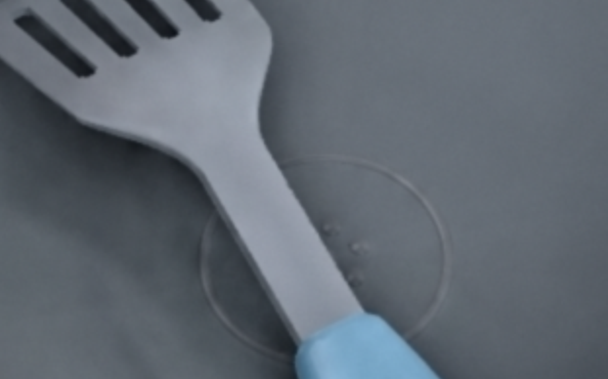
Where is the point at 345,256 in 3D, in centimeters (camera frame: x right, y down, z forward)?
(0.6, 0.9, 36.2)

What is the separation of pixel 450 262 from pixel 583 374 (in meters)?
0.024

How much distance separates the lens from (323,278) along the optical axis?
0.345 m

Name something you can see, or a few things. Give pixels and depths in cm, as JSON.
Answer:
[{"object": "spatula", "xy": [194, 98], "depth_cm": 35.6}]

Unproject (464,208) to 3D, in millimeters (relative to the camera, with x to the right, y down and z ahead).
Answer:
(22, 3, 366)

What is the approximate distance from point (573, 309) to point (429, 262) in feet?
0.067

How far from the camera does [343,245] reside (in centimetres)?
36.3

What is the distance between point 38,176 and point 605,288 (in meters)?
0.079

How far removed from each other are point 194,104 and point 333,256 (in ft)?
0.092

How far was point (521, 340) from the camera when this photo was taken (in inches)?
13.94

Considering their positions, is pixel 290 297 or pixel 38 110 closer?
pixel 290 297

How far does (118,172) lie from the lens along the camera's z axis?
1.212 ft

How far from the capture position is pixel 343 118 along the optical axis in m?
0.374

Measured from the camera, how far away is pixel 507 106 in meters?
0.375

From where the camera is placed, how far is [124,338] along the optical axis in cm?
35.5

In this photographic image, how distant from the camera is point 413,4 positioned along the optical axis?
385 mm
